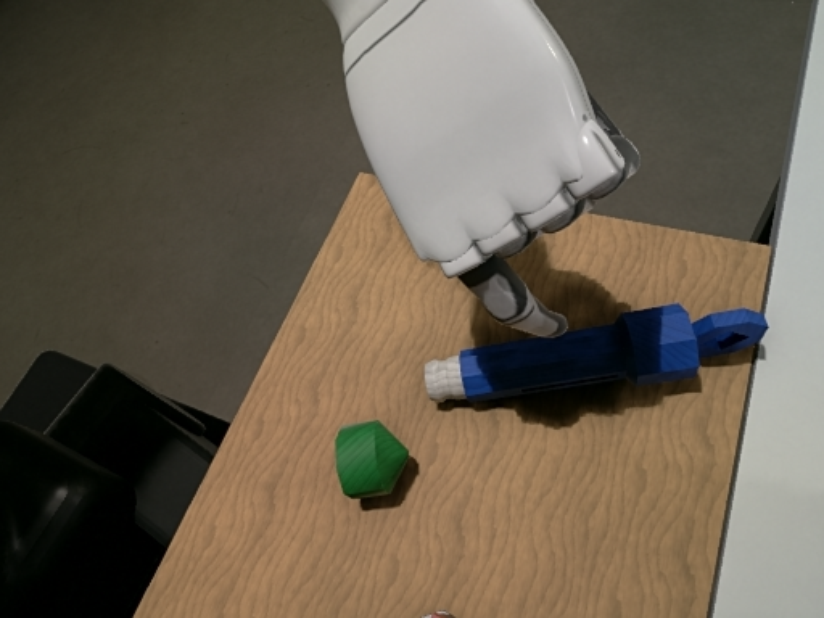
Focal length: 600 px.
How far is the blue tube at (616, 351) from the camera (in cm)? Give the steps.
Actual span ~ 17.3 cm
Edges: (425, 383), (767, 326)
Span in the image = sqrt((767 - 425)**2 + (383 - 326)**2) = 347 px
Distance = focal length * actual span / span in the image = 600 * 17.3 / 347 = 29.9 cm
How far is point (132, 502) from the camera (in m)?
0.55
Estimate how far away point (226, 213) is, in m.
1.49
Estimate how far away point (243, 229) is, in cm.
145.3
